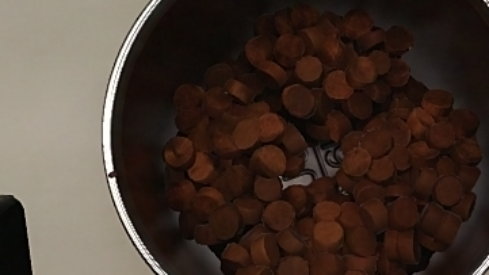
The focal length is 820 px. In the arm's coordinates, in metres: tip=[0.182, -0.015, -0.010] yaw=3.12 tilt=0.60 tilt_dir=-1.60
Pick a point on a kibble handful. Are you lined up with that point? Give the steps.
Kibble handful: at (317, 221)
Spot straight below the gripper: (344, 254)
Offset right in the picture ≈ -0.006 m
Offset up in the picture ≈ 0.008 m
Picture right, in the arm's axes = (cos(yaw), sin(yaw)) = (cos(3.12), sin(3.12)) = (-1.000, 0.022)
Picture up, in the arm's axes = (-sin(yaw), cos(yaw)) = (-0.022, -1.000)
Move = offset right × picture right + offset up × picture up = -0.006 × (-1.000, 0.022) + 0.008 × (-0.022, -1.000) = (0.006, -0.008) m
Goal = tip + move = (0.182, -0.015) + (0.006, -0.008) = (0.188, -0.023) m
Distance to move = √(0.006² + (-0.008)²) = 0.010 m
Lined up (within 0.02 m)? 0.010 < 0.02, so yes
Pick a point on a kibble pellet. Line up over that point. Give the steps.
Kibble pellet: at (182, 146)
Spot straight below the gripper: (344, 254)
Offset right in the picture ≈ -0.038 m
Offset up in the picture ≈ 0.024 m
Picture right, in the arm's axes = (cos(yaw), sin(yaw)) = (cos(3.12), sin(3.12)) = (-1.000, 0.022)
Picture up, in the arm's axes = (-sin(yaw), cos(yaw)) = (-0.022, -1.000)
Move = offset right × picture right + offset up × picture up = -0.038 × (-1.000, 0.022) + 0.024 × (-0.022, -1.000) = (0.037, -0.025) m
Goal = tip + move = (0.182, -0.015) + (0.037, -0.025) = (0.219, -0.040) m
Distance to move = √(0.037² + (-0.025)²) = 0.045 m
Lined up to begin with (within 0.02 m)? 0.045 ≥ 0.02, so no
